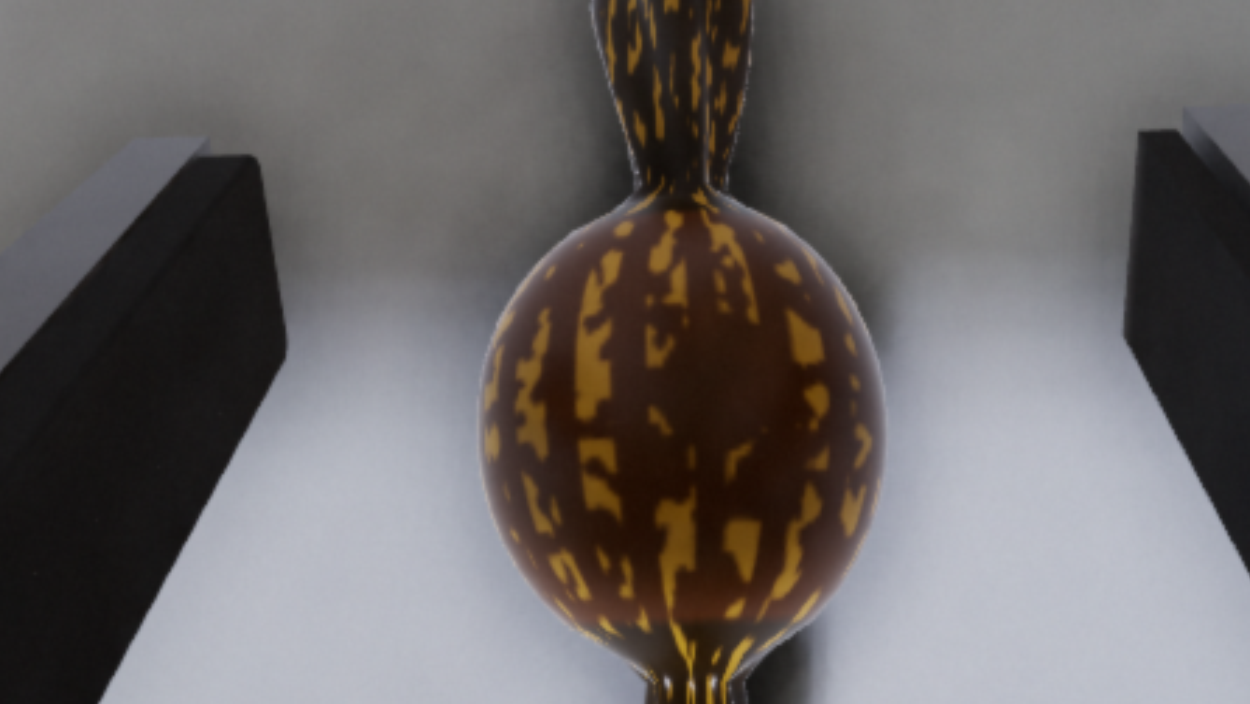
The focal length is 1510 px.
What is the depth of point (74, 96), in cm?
11.3
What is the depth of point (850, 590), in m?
0.100
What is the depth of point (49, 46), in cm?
11.4
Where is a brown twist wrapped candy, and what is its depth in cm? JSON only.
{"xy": [676, 483], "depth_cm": 7.9}
